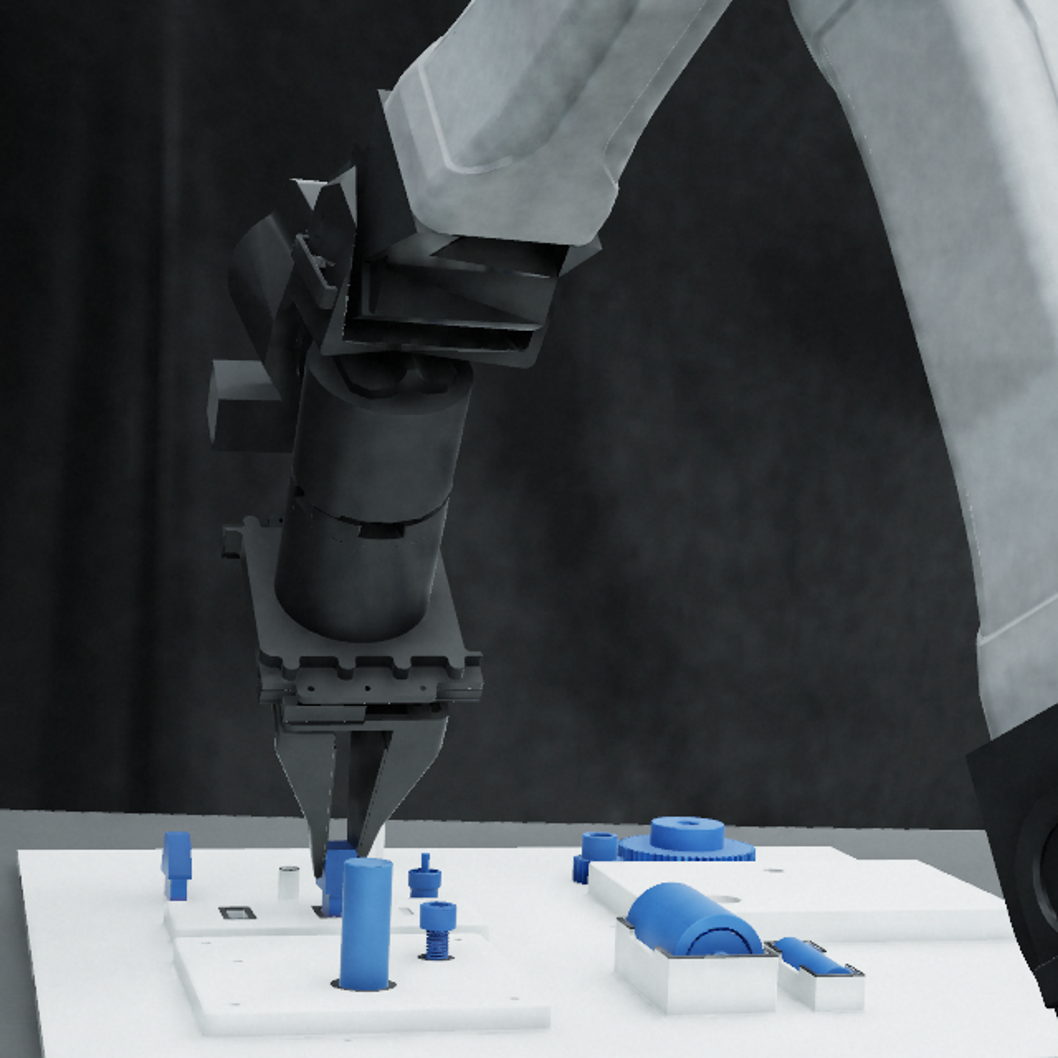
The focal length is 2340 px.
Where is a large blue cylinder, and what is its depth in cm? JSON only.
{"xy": [670, 916], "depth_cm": 80.5}
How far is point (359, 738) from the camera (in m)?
0.884
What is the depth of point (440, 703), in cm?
84.8
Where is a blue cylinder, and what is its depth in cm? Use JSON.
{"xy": [359, 961], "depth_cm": 76.4}
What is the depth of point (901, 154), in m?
0.526
